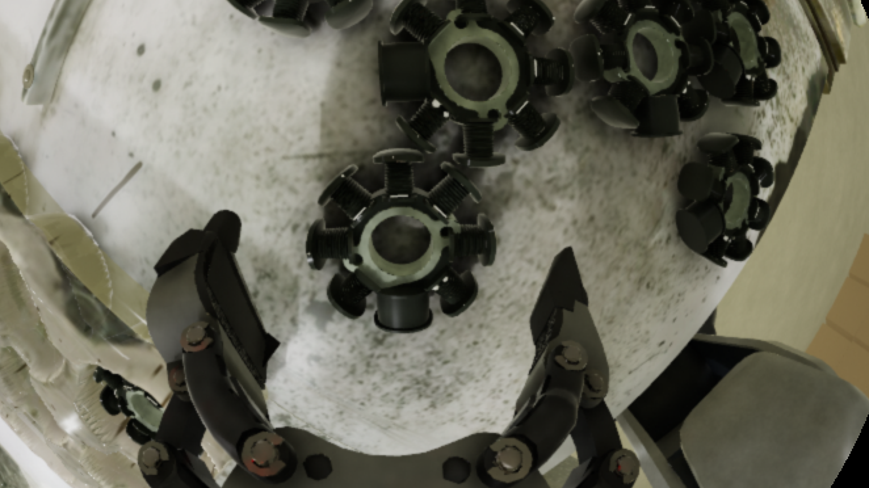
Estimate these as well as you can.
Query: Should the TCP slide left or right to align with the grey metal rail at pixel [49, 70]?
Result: left
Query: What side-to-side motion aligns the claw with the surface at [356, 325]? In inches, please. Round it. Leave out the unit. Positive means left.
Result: 1
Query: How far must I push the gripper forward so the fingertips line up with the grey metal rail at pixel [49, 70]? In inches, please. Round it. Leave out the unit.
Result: 3
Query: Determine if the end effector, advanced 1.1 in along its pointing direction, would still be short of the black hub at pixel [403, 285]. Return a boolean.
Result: False
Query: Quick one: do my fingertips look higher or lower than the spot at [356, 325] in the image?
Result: Higher
